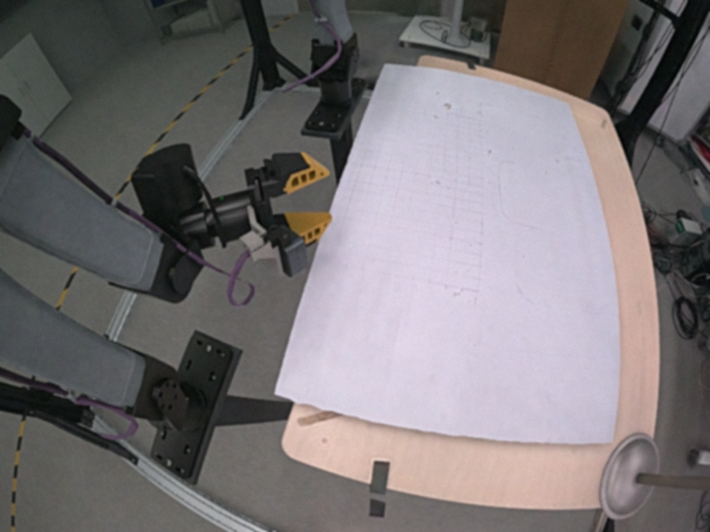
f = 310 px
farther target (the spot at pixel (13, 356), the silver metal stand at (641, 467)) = silver metal stand at (641, 467)
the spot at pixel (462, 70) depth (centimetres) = 71
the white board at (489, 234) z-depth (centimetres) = 45
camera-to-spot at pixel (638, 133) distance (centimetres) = 101
